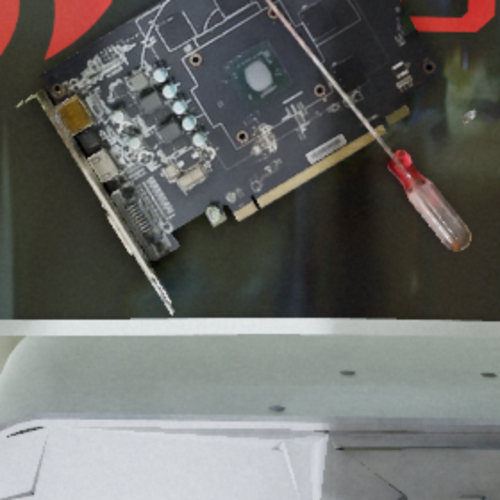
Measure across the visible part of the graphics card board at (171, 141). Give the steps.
Actual size: about 12.3 cm
Edges: (100, 199), (297, 41)
Size in the image = sqrt((297 - 100)^2 + (199 - 41)^2) = 253 px
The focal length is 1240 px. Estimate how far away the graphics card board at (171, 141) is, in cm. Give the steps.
Distance from the camera = focal length * actual size / size in the image = 1240 * 12.3 / 253 = 60.3 cm
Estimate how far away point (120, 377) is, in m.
0.68
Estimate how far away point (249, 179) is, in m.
0.61
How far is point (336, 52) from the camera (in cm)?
60.3
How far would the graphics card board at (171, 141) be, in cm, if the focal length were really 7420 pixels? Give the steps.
Distance from the camera = focal length * actual size / size in the image = 7420 * 12.3 / 253 = 360.7 cm
